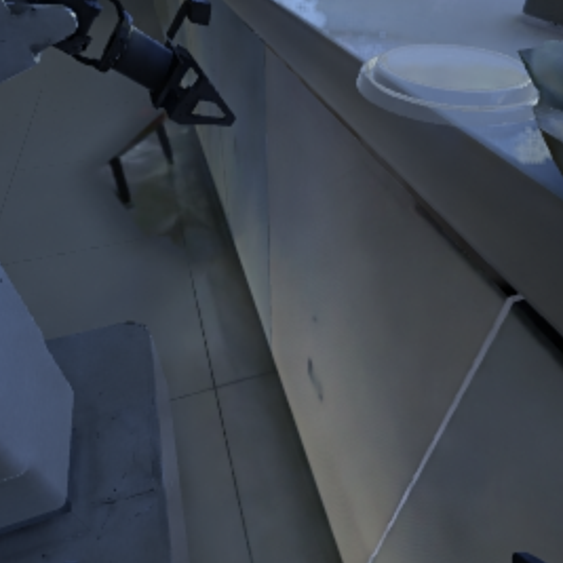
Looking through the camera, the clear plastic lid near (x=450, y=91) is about 161 mm away.
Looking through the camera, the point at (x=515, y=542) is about 238 mm away.
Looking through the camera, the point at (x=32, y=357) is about 513 mm away.
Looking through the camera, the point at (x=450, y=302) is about 236 mm away.
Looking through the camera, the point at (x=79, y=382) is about 733 mm away.
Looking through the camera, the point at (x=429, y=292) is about 254 mm away.
